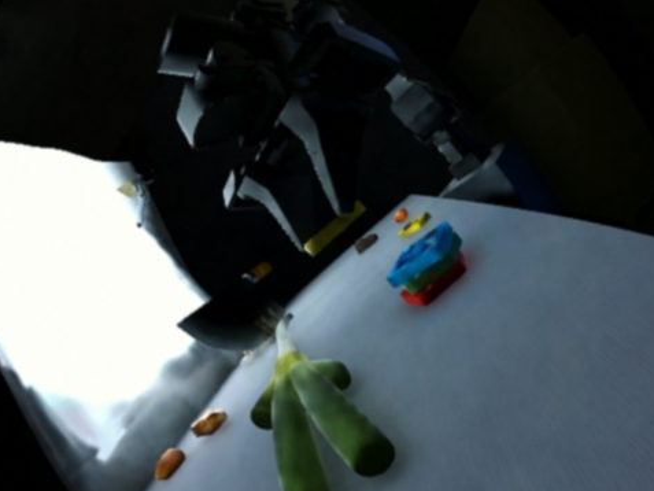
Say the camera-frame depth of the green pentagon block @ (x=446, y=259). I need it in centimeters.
around 17.0cm

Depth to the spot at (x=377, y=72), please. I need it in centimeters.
around 18.3cm

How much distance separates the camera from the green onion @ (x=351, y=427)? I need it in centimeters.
around 9.1cm

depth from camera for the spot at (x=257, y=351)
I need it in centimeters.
around 54.8cm

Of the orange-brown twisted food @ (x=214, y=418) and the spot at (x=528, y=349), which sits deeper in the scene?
the orange-brown twisted food @ (x=214, y=418)

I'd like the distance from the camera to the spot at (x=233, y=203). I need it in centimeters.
around 26.9cm

